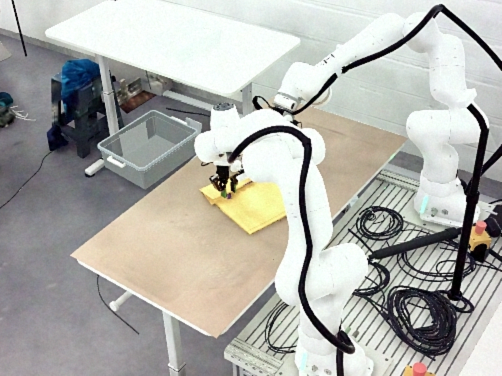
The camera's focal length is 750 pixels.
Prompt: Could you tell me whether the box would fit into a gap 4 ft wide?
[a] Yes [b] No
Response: [a]

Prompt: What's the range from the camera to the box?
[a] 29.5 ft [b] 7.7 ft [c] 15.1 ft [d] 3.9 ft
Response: [c]

